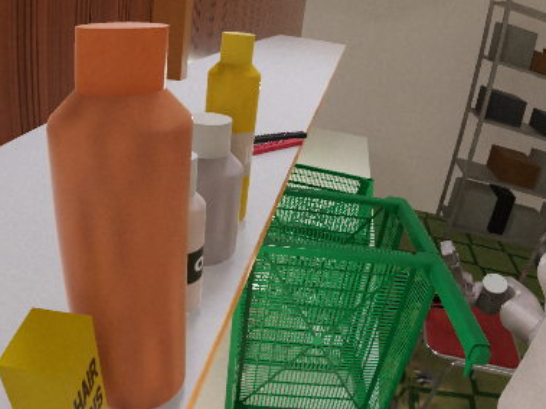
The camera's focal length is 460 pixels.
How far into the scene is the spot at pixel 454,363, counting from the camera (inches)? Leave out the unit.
57.3
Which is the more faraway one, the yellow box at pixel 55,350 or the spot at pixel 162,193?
spot at pixel 162,193
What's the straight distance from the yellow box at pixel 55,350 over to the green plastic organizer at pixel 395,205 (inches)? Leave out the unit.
27.6
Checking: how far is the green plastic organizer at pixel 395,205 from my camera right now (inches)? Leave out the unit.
30.1
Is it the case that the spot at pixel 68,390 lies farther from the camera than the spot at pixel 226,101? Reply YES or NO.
NO.
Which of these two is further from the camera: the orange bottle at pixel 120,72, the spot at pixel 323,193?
spot at pixel 323,193
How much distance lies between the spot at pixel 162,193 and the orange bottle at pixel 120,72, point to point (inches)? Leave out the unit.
1.5
